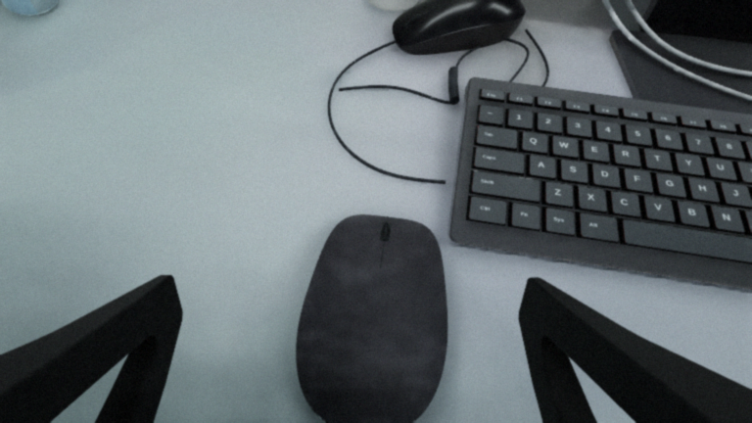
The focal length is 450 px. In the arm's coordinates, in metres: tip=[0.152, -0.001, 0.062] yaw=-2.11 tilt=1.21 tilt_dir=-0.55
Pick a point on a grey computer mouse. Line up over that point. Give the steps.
Grey computer mouse: pixel (397, 293)
Where the gripper would land: (349, 382)
Error right in the picture ≈ 0.019 m
Error up in the picture ≈ 0.036 m
Picture right, in the arm's axes = (cos(yaw), sin(yaw)) = (cos(-2.11), sin(-2.11)) = (-0.513, -0.858)
Picture up, in the arm's axes = (-sin(yaw), cos(yaw)) = (0.858, -0.513)
Move = error right × picture right + error up × picture up = 0.019 × (-0.513, -0.858) + 0.036 × (0.858, -0.513) = (0.021, -0.035) m
Goal = tip + move = (0.152, -0.001) + (0.021, -0.035) = (0.173, -0.036) m
Distance to move = √(0.021² + (-0.035)²) = 0.041 m
Lined up to begin with (within 0.02 m)? 0.041 ≥ 0.02, so no
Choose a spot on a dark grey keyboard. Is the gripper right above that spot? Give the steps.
Dark grey keyboard: pixel (624, 158)
Where the gripper would land: (349, 382)
Error right in the picture ≈ 0.163 m
Error up in the picture ≈ 0.135 m
Picture right, in the arm's axes = (cos(yaw), sin(yaw)) = (cos(-2.11), sin(-2.11)) = (-0.513, -0.858)
Picture up, in the arm's axes = (-sin(yaw), cos(yaw)) = (0.858, -0.513)
Move = error right × picture right + error up × picture up = 0.163 × (-0.513, -0.858) + 0.135 × (0.858, -0.513) = (0.032, -0.209) m
Goal = tip + move = (0.152, -0.001) + (0.032, -0.209) = (0.184, -0.210) m
Distance to move = √(0.032² + (-0.209)²) = 0.211 m
Lined up (within 0.02 m)? 0.211 ≥ 0.02, so no
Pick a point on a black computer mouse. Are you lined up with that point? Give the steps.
Black computer mouse: pixel (433, 30)
Where the gripper would land: (349, 382)
Error right in the picture ≈ 0.060 m
Error up in the picture ≈ 0.271 m
Picture right, in the arm's axes = (cos(yaw), sin(yaw)) = (cos(-2.11), sin(-2.11)) = (-0.513, -0.858)
Picture up, in the arm's axes = (-sin(yaw), cos(yaw)) = (0.858, -0.513)
Move = error right × picture right + error up × picture up = 0.060 × (-0.513, -0.858) + 0.271 × (0.858, -0.513) = (0.202, -0.191) m
Goal = tip + move = (0.152, -0.001) + (0.202, -0.191) = (0.354, -0.192) m
Distance to move = √(0.202² + (-0.191)²) = 0.278 m
Lined up (within 0.02 m)? 0.278 ≥ 0.02, so no
